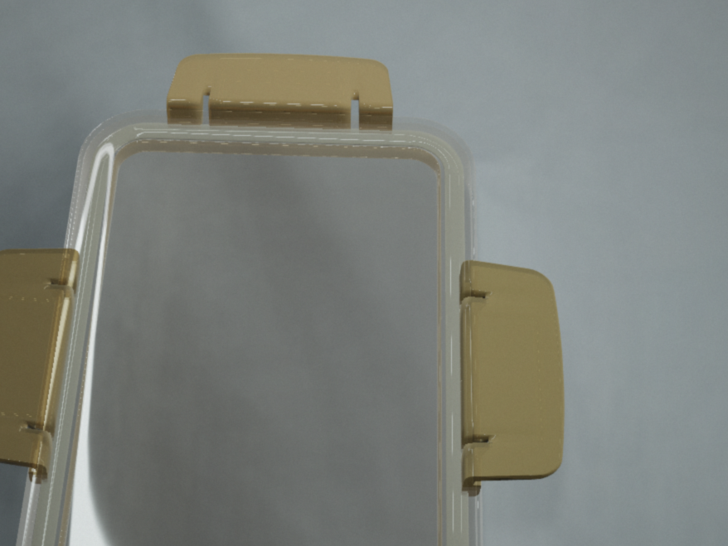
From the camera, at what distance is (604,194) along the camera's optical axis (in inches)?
18.77

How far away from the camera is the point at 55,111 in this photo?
0.49 metres

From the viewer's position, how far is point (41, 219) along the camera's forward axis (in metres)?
0.47

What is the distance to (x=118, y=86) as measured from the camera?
1.633 ft

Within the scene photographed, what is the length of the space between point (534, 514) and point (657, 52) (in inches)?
6.52

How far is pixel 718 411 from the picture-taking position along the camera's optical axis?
17.12 inches

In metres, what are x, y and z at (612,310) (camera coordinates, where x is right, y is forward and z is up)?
(0.068, 0.453, -0.010)

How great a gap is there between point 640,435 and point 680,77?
0.13 m

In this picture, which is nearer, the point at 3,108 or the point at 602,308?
the point at 602,308

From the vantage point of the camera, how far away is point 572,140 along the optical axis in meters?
0.49

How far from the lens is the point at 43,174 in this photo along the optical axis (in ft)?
1.57

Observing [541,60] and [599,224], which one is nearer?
[599,224]

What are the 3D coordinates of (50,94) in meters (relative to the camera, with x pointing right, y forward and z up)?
(-0.093, 0.495, 0.053)

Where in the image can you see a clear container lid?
[273,395]

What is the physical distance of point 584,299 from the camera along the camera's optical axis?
455 millimetres

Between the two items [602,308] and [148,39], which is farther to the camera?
[148,39]

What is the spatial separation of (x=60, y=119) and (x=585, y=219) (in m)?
0.16

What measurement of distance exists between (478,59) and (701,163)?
75 mm
